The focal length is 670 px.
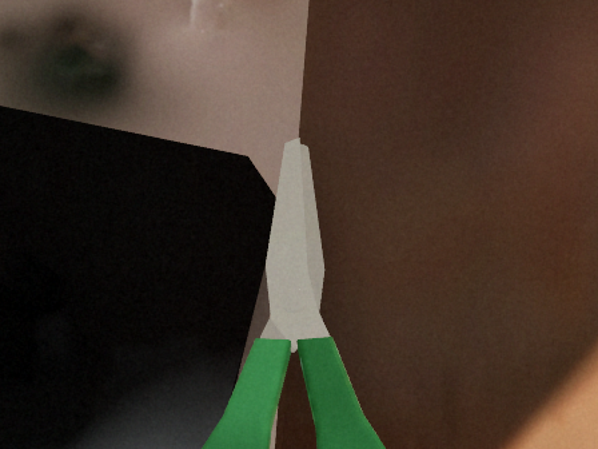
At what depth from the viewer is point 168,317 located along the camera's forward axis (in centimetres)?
88.7

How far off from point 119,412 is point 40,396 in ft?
0.340

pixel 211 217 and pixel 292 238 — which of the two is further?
pixel 211 217

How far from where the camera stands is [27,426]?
839 mm

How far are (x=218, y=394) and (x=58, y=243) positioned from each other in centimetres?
30.5

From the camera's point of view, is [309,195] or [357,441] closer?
[357,441]

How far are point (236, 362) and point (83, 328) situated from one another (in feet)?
0.683

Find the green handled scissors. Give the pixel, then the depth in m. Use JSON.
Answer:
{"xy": [291, 247], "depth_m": 0.152}

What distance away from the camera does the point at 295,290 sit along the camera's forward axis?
0.143 meters

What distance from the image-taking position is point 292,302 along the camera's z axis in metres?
0.141

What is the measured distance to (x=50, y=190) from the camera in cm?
95.5

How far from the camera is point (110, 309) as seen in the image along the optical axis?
89.2 cm

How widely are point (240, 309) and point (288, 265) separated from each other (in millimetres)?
752

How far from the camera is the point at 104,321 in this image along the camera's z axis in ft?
2.909

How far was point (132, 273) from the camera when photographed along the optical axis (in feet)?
2.986

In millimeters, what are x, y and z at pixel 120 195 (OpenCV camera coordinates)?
(-249, -39, 951)

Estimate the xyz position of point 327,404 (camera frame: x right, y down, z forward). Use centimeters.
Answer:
(0.5, 3.4, 12.5)

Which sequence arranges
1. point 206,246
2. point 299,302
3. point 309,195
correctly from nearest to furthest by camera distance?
point 299,302 < point 309,195 < point 206,246
